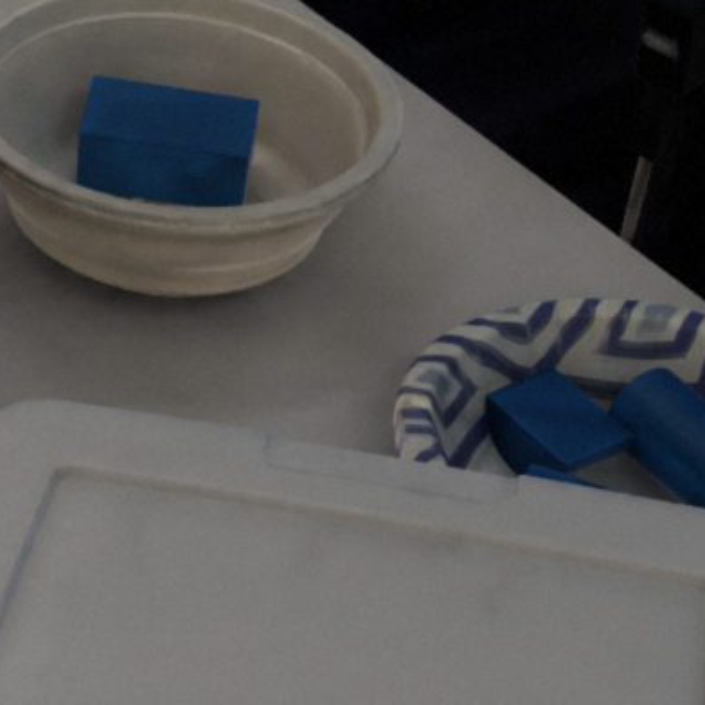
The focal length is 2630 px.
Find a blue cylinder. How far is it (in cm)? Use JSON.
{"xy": [689, 434], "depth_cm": 81.0}
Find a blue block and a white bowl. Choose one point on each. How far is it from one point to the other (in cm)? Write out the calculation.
Blue block: at (146, 128), depth ~ 92.2 cm
White bowl: at (24, 94), depth ~ 94.1 cm
Gap in the image plane ~ 4.5 cm
Depth gap = 94.1 - 92.2 = 1.9 cm
Straight-line distance = sqrt(gap in the image plane**2 + depth gap**2) = sqrt(4.5**2 + 1.9**2) = 4.9 cm
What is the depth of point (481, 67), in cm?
250.0
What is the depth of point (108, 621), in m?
0.592
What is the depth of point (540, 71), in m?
2.502
